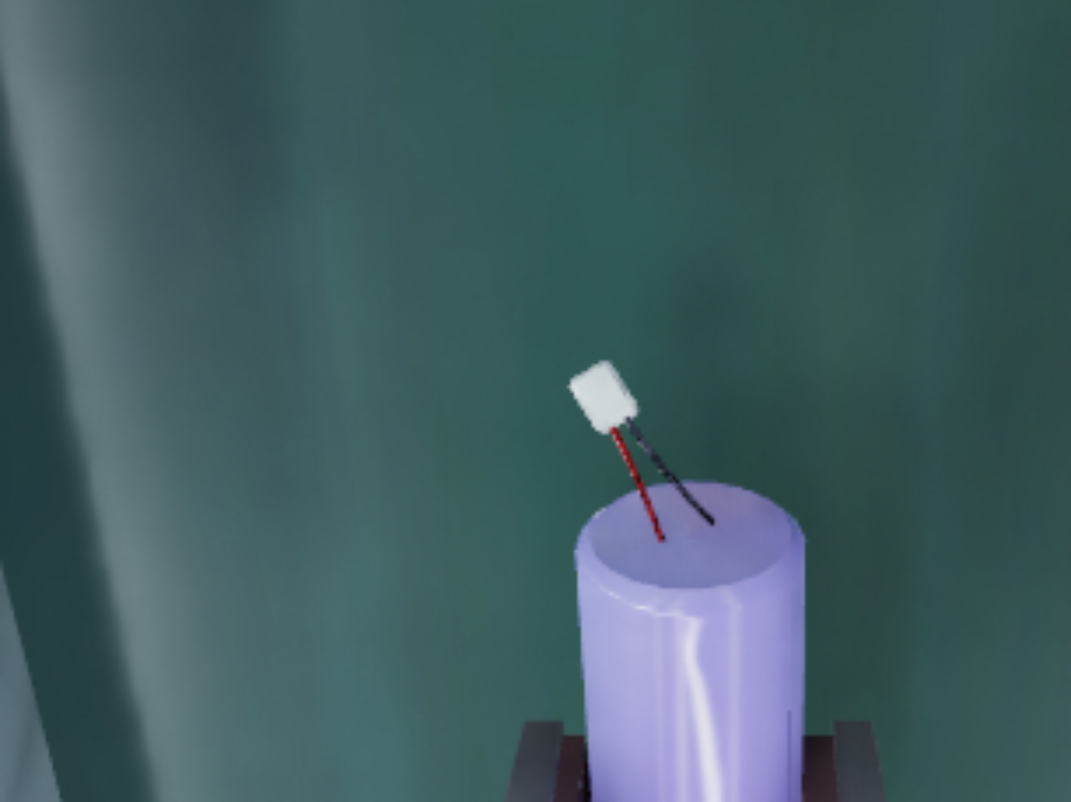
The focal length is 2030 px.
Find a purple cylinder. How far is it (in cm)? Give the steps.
Pixel: (729, 723)
Edge pixels: (588, 756), (800, 752)
Span in pixels = √((800 - 588)² + (756 - 752)²) = 212 px
Physical span ≈ 1.8 cm
Distance from the camera = focal length · physical span / span in pixels = 2030 · 1.8 / 212 = 17.2 cm
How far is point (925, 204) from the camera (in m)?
0.185
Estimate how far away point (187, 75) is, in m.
0.170
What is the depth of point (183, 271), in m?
0.180
